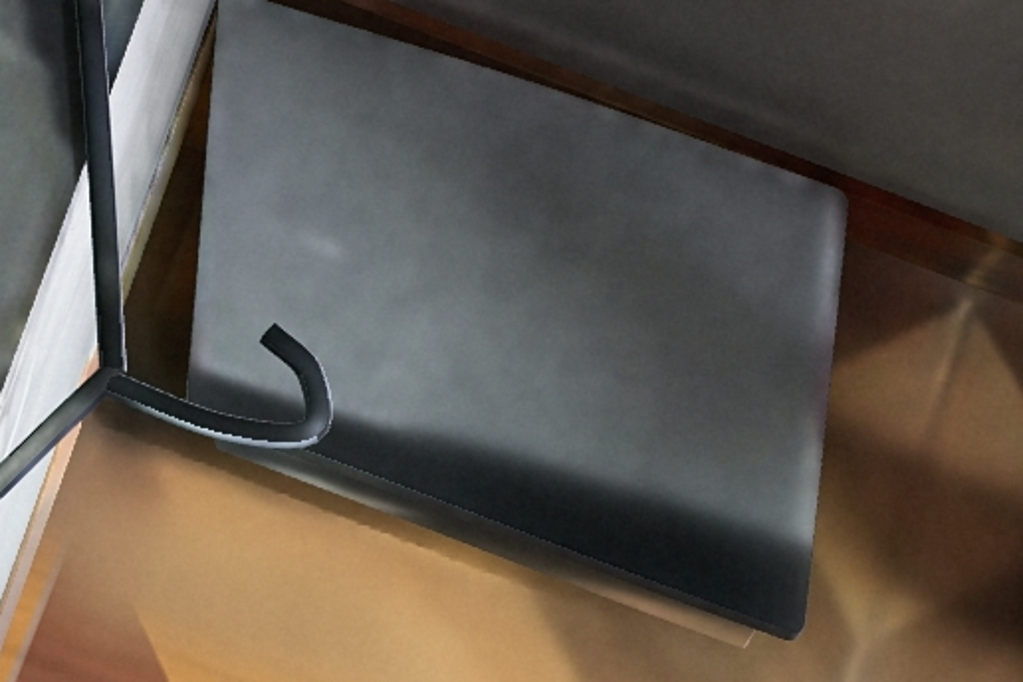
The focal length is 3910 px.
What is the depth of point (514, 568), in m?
2.229
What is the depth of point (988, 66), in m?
2.051
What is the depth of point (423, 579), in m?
2.222
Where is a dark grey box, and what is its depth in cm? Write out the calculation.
Pixel: (571, 244)
Opposite edges: (202, 198), (826, 419)
Size in the image = sqrt((826 - 202)^2 + (419 - 198)^2) = 662 px
Real size: about 36.5 cm
Depth = focal length * real size / size in the image = 3910 * 36.5 / 662 = 215.6 cm
